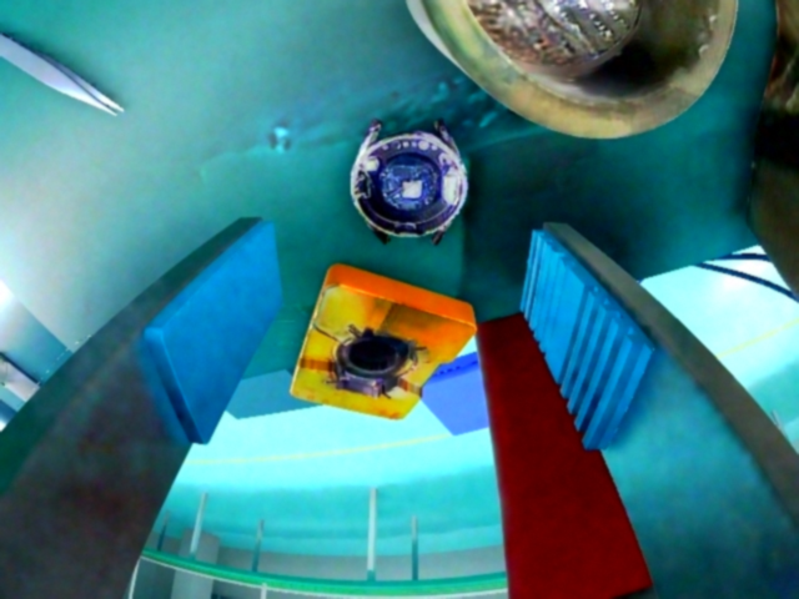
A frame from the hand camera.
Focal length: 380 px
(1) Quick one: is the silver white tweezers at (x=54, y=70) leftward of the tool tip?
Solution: Yes.
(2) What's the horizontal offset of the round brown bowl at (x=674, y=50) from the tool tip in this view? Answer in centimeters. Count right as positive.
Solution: +8
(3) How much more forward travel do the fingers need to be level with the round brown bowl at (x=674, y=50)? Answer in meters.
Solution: 0.02
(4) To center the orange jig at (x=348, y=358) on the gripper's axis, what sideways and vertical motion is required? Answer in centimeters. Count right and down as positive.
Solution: -3, +9
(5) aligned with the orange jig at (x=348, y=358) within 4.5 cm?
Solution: No.
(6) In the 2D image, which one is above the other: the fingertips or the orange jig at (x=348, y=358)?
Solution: The fingertips.
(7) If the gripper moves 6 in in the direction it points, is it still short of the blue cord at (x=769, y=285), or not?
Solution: No.
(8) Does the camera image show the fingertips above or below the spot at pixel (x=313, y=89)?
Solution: Below.
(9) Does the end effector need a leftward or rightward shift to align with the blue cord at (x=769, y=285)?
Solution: right
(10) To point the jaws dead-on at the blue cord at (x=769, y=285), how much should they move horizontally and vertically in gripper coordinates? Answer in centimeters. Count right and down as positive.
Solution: +25, +4
